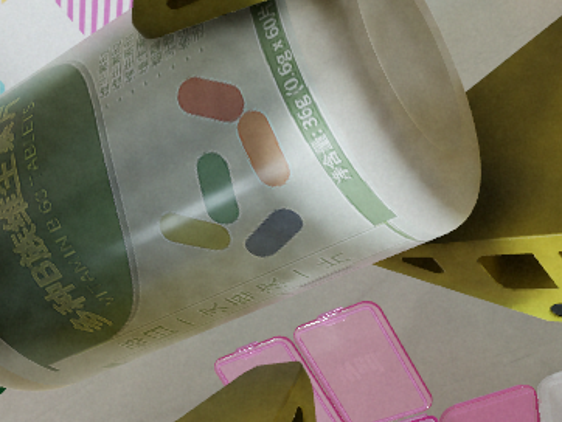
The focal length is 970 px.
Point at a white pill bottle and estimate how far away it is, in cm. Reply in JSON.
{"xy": [79, 163], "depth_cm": 13.4}
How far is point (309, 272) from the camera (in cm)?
13.6
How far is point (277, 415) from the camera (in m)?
0.15
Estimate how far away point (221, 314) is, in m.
0.15
